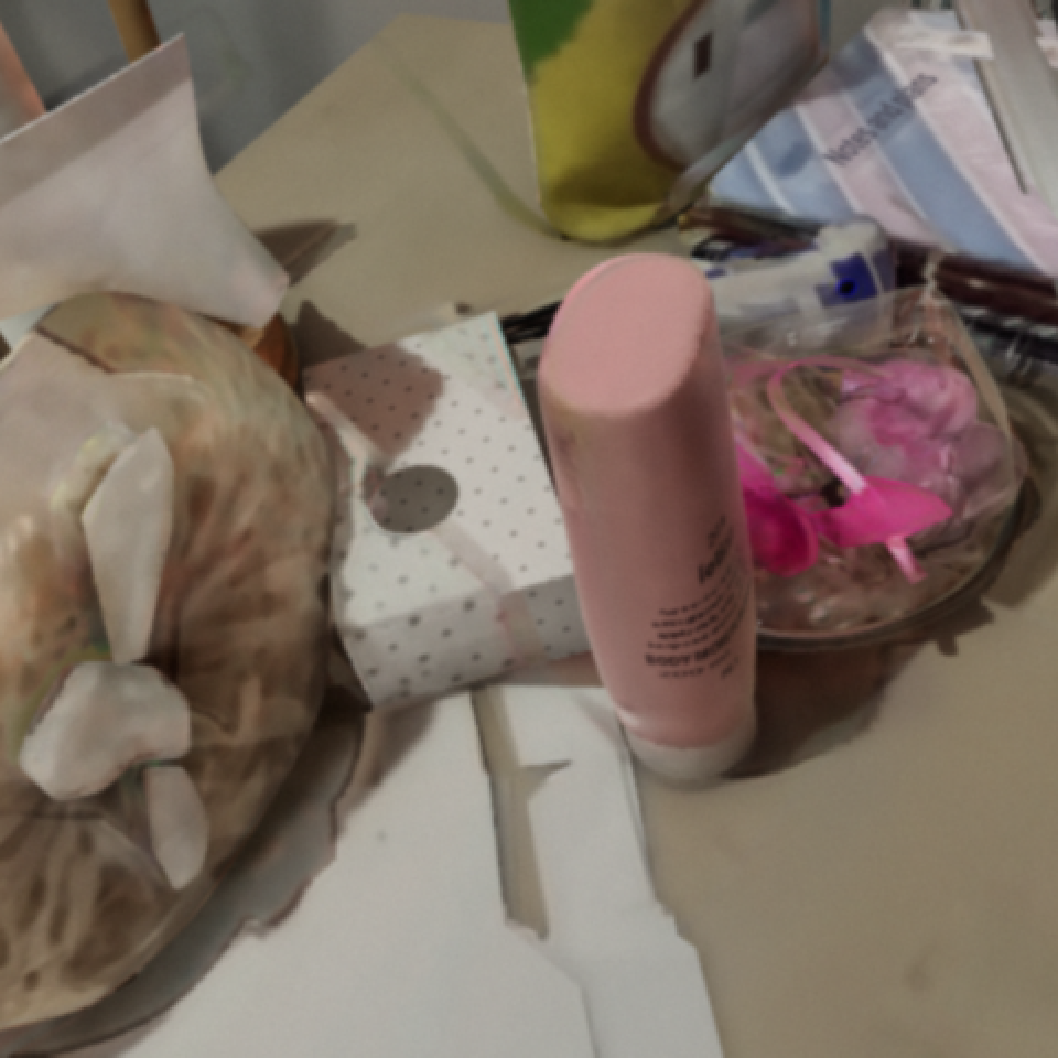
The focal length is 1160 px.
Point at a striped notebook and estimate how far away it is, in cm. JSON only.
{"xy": [900, 102], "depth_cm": 47.1}
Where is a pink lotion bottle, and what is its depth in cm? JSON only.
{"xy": [627, 322], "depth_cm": 24.5}
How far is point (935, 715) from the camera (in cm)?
34.3
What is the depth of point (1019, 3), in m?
0.490
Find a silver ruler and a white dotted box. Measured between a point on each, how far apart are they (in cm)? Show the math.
Silver ruler: at (1023, 76), depth ≈ 45.8 cm
White dotted box: at (490, 587), depth ≈ 36.2 cm
Difference across the image ≈ 29.4 cm
Depth difference = 45.8 - 36.2 = 9.6 cm
Total distance = sqrt(difference across the image^2 + depth difference^2) = sqrt(29.4^2 + 9.6^2) = 30.9 cm
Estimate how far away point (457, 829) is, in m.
0.355
